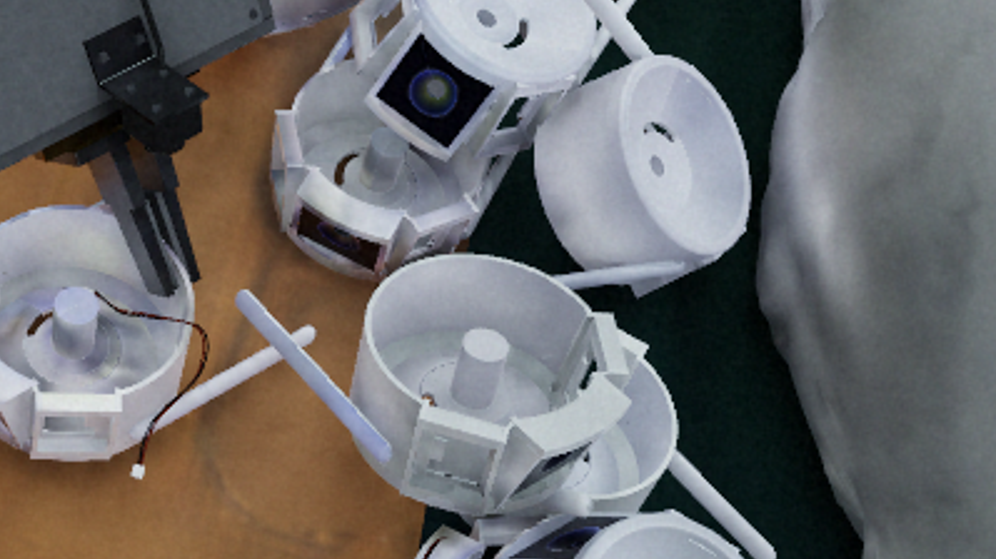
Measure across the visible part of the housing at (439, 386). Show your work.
True size ≈ 10.6 cm
Opposite edges: (418, 262), (462, 513)
Size in pixels = sqrt((462 - 418)^2 + (513 - 262)^2) = 255 px
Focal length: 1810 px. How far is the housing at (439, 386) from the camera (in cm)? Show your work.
Depth = focal length * true size / size in pixels = 1810 * 10.6 / 255 = 75.2 cm
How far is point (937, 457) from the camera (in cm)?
75.9
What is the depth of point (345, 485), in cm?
80.7
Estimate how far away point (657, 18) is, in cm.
100.2
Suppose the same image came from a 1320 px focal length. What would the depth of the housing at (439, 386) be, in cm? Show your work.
Depth = focal length * true size / size in pixels = 1320 * 10.6 / 255 = 54.9 cm
